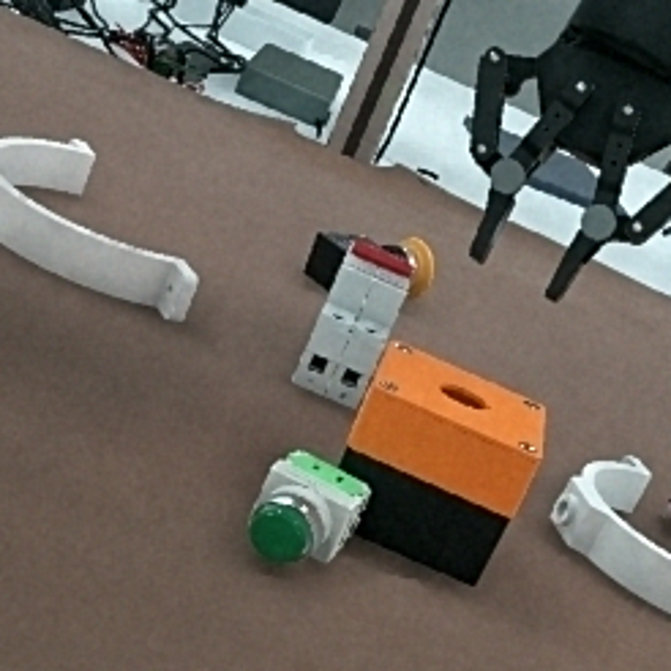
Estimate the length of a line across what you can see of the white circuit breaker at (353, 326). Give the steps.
Actual span: about 8.0 cm
Edges: (324, 394), (385, 254)
Span in pixels = sqrt((385 - 324)^2 + (394 - 254)^2) = 153 px
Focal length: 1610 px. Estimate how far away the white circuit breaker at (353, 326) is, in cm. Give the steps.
Depth = focal length * actual span / span in pixels = 1610 * 8.0 / 153 = 84.2 cm
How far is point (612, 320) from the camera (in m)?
1.235
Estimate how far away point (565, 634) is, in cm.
69.2
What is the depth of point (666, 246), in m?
1.638
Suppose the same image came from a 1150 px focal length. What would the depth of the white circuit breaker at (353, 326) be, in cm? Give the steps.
Depth = focal length * actual span / span in pixels = 1150 * 8.0 / 153 = 60.1 cm
